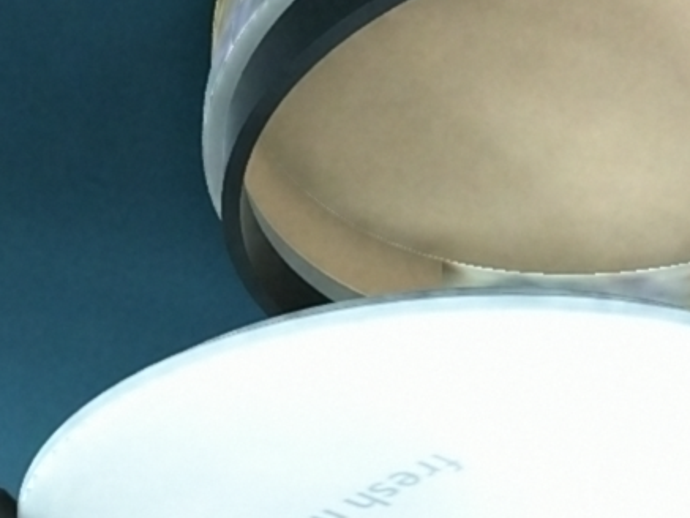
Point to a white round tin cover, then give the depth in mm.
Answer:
(591, 496), 126 mm

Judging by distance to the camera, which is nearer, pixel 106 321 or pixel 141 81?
pixel 141 81

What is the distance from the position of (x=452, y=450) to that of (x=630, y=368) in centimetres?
1.6

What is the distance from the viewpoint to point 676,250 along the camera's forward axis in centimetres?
17.9

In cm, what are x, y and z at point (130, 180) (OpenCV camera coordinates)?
(-2.3, -0.8, 17.1)

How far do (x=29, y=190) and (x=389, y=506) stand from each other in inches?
2.56

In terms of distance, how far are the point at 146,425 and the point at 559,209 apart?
0.231ft

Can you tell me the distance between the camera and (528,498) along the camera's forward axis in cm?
12.6

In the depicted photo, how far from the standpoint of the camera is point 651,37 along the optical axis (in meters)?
0.150

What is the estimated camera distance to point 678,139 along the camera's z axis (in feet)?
0.532

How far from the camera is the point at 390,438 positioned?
4.61 inches

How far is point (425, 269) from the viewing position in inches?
7.00

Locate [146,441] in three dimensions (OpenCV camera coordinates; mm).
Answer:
(-15, 13, 117)

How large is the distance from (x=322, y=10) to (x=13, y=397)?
0.104 metres

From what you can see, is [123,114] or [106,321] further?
[106,321]

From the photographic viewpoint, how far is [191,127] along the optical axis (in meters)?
0.163

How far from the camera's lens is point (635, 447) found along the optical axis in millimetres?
119
